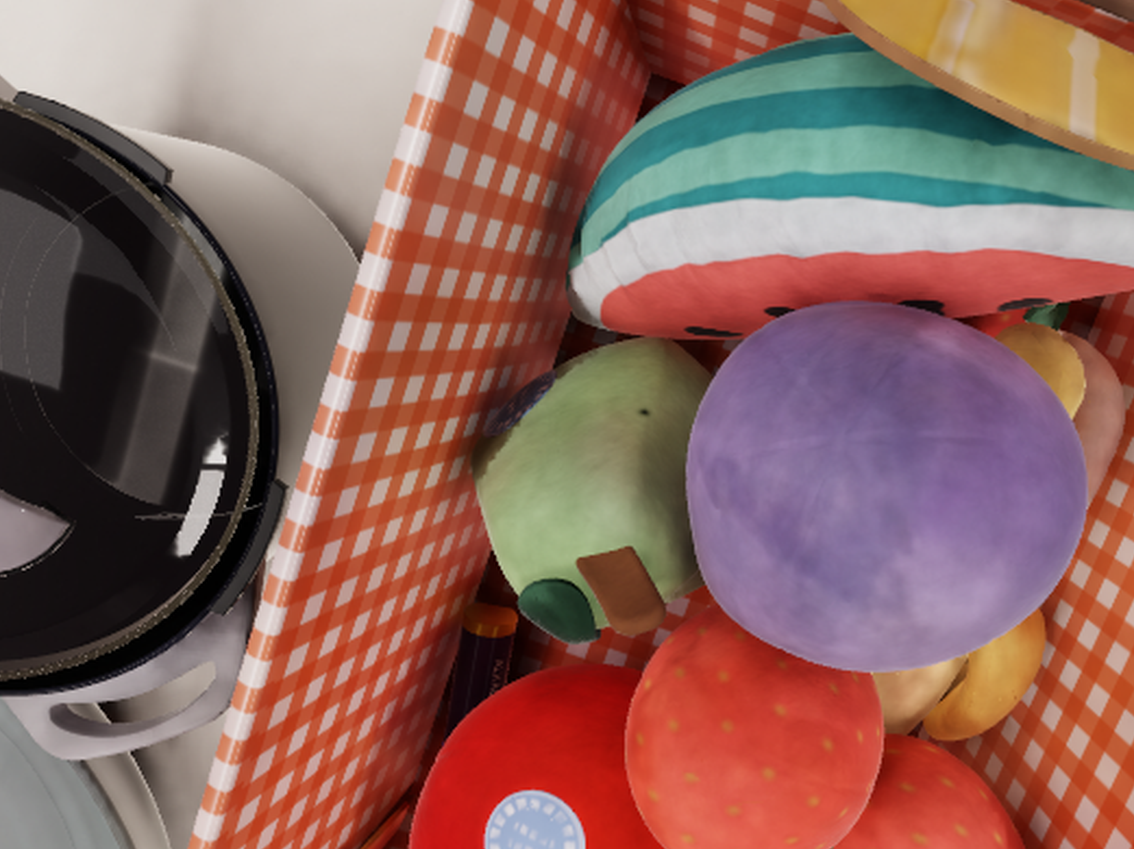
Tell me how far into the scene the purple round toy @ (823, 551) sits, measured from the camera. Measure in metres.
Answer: Approx. 0.143 metres.
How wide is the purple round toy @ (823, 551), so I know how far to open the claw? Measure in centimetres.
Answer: Approx. 6.4 centimetres.
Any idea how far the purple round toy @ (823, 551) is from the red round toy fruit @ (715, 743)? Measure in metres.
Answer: Approx. 0.048 metres.
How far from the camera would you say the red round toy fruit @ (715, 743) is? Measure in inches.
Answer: Approx. 6.6 inches.
